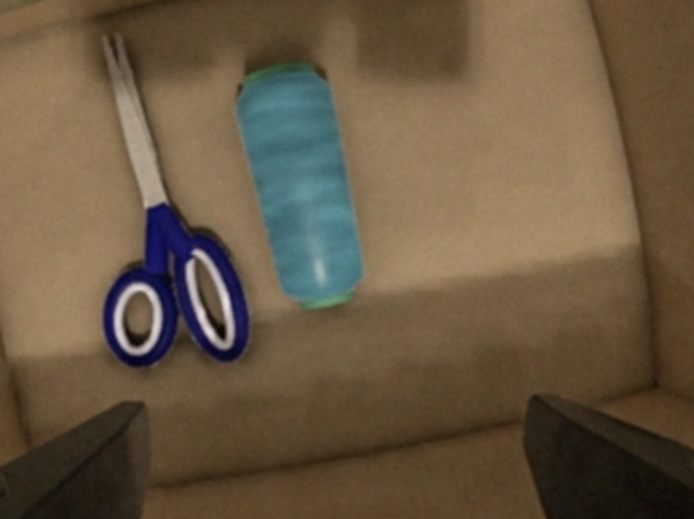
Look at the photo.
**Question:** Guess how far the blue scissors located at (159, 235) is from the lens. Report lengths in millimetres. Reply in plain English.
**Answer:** About 347 mm.

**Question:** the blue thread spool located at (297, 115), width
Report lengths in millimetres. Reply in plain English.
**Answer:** Something like 46 mm.

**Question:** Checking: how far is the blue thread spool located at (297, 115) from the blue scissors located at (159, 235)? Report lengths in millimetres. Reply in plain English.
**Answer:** Estimated: 100 mm.

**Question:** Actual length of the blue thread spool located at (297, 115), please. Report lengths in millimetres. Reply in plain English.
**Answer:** Somewhere around 121 mm.

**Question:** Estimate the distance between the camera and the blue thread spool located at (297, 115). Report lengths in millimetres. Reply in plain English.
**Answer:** 305 mm.

